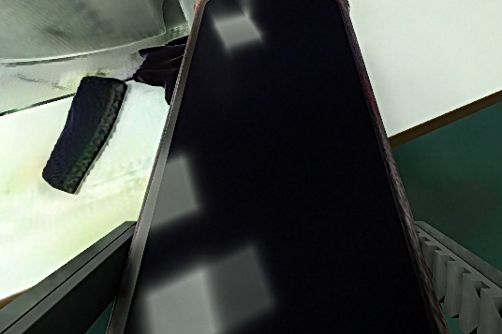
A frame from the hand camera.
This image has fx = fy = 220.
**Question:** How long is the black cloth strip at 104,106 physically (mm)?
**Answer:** I'd put the black cloth strip at 104,106 at 74 millimetres.

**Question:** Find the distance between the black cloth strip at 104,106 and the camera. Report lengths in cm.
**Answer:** It's roughly 14.3 centimetres from the lens.

